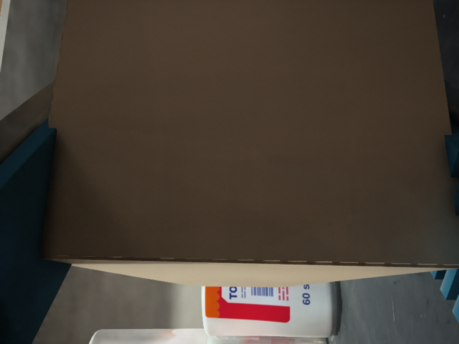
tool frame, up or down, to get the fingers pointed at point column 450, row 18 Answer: down
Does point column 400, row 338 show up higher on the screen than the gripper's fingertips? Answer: no
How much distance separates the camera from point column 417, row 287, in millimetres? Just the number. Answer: 324
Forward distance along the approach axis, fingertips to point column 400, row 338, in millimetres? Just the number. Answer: 157
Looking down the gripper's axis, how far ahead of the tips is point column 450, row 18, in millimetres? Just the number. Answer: 214
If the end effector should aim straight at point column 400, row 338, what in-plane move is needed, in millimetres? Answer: right 142; down 271
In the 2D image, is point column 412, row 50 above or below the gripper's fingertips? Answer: above
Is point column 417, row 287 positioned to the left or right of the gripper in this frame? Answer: right
